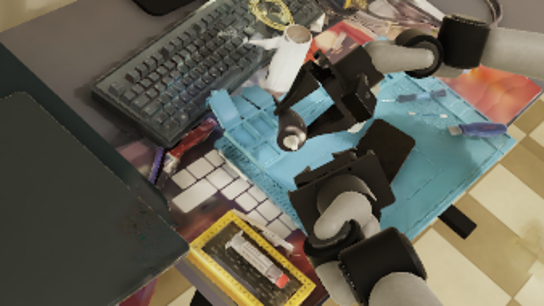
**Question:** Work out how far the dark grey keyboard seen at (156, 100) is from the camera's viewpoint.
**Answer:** roughly 41.1 inches

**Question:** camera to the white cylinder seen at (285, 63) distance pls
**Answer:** roughly 44.8 inches

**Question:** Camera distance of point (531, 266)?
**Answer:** roughly 84.3 inches

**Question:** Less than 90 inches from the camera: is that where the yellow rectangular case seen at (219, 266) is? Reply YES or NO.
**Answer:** YES

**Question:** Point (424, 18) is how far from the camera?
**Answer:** roughly 56.4 inches

